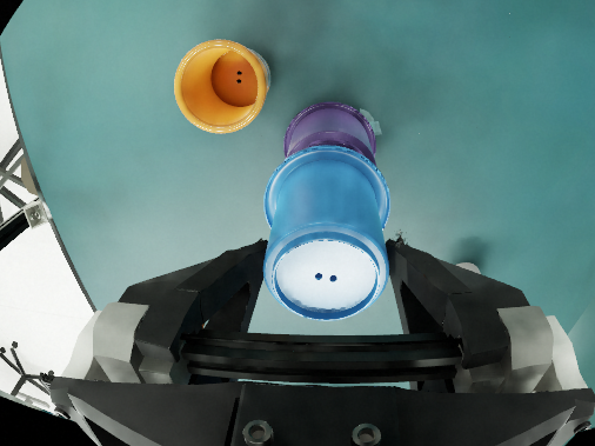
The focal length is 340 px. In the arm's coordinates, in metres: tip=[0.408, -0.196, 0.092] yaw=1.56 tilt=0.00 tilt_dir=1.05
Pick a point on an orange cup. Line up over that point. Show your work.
Orange cup: at (206, 72)
Where the gripper would land: (327, 191)
Offset right in the picture ≈ -0.087 m
Offset up in the picture ≈ 0.078 m
Picture right, in the arm's axes = (cos(yaw), sin(yaw)) = (cos(1.56), sin(1.56)) = (0.011, 1.000)
Picture up, in the arm's axes = (-sin(yaw), cos(yaw)) = (-1.000, 0.011)
Move = offset right × picture right + offset up × picture up = -0.087 × (0.011, 1.000) + 0.078 × (-1.000, 0.011) = (-0.079, -0.086) m
Goal = tip + move = (0.408, -0.196) + (-0.079, -0.086) = (0.329, -0.282) m
Distance to move = √((-0.079)² + (-0.086)²) = 0.117 m
Lined up before the move (within 0.02 m)? 0.117 ≥ 0.02, so no
